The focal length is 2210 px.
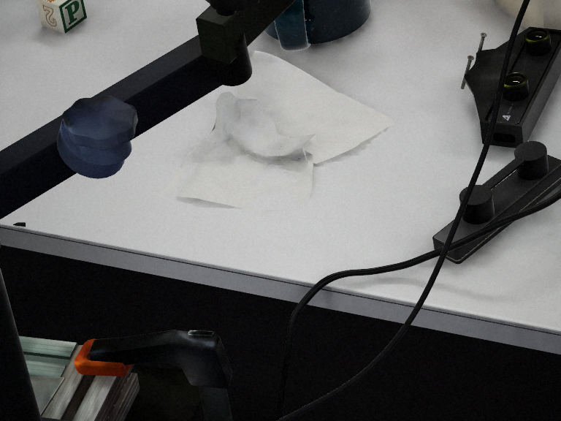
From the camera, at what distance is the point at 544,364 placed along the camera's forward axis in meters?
2.659

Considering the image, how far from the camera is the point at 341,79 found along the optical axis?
1.821m

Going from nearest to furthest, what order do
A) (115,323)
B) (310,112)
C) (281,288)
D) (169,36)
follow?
(281,288), (310,112), (169,36), (115,323)

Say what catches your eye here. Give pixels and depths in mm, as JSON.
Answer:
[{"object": "crumpled white tissue", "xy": [244, 164], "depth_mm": 1740}, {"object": "black cable", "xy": [390, 269], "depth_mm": 1608}]

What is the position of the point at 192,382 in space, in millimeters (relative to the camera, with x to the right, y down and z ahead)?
(-60, 117, 1507)

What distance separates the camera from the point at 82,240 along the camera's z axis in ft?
5.572

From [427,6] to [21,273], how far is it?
117.0 cm

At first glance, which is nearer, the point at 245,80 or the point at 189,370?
the point at 245,80

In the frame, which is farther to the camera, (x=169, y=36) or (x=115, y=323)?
(x=115, y=323)

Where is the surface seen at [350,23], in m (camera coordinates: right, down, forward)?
(0.059, -0.158, 1.862)

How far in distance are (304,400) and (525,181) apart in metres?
1.053

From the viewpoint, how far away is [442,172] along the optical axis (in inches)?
67.07

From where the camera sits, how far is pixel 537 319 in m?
1.556

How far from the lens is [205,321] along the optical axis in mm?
2804

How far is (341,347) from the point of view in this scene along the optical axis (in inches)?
107.51

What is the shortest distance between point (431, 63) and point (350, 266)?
262 mm

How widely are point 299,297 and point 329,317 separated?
114.3 cm

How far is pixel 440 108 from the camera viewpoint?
5.809ft
